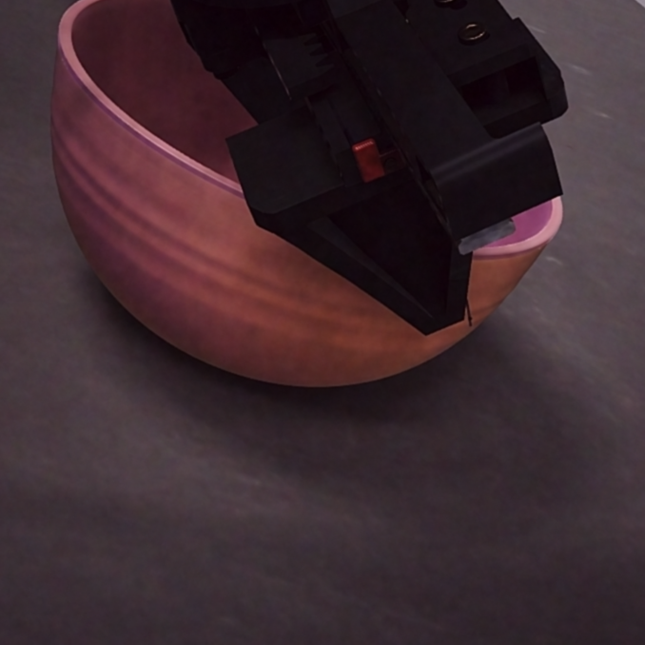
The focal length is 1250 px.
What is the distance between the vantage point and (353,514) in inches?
12.64

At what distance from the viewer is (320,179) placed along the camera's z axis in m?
0.218

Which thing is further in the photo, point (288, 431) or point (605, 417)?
point (605, 417)

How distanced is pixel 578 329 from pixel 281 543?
202 mm

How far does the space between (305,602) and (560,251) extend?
0.903 ft

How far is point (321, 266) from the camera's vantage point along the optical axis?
11.51 inches

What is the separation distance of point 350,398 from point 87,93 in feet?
0.396

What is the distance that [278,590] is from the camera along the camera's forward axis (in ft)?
0.941

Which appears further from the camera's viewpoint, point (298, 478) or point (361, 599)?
point (298, 478)

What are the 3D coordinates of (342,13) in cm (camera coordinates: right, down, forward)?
(0.3, -5.3, 21.5)

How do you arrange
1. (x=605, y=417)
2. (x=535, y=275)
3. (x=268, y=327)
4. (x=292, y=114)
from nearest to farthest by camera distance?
(x=292, y=114) → (x=268, y=327) → (x=605, y=417) → (x=535, y=275)

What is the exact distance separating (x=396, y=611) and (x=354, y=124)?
0.434ft

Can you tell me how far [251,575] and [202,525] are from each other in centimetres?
1.8

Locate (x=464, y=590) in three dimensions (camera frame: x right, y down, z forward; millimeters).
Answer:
(36, 67, 312)

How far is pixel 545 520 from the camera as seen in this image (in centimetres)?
35.1

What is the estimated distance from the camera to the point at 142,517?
0.954 feet

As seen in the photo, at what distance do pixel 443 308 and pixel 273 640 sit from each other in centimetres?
8.3

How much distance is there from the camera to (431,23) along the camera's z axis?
0.217m

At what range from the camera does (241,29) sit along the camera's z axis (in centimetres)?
24.3

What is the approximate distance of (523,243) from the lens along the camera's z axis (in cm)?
31.9

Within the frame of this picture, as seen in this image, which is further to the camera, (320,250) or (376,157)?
(320,250)

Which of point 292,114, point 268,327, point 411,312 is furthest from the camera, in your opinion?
point 268,327

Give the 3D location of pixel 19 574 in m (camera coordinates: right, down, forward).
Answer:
(-0.064, 0.053, 0.262)
